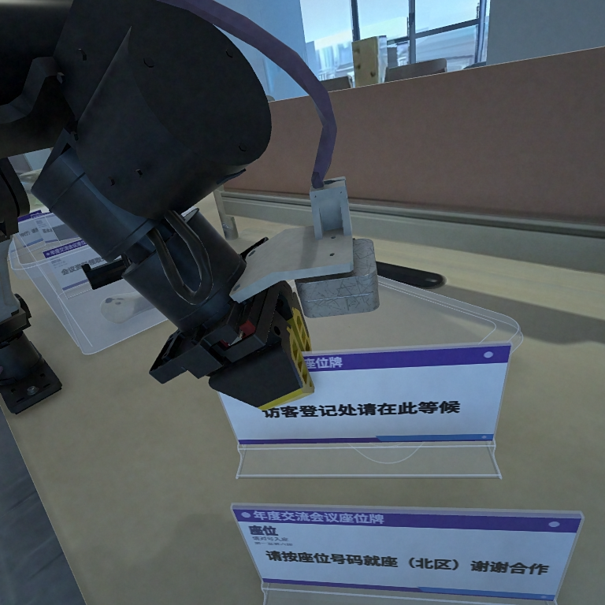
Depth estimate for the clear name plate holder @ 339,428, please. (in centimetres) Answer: About 29.7 cm
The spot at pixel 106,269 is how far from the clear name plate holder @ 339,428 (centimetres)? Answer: About 46.2 cm
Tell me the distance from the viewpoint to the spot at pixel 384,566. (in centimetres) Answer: About 25.7 cm
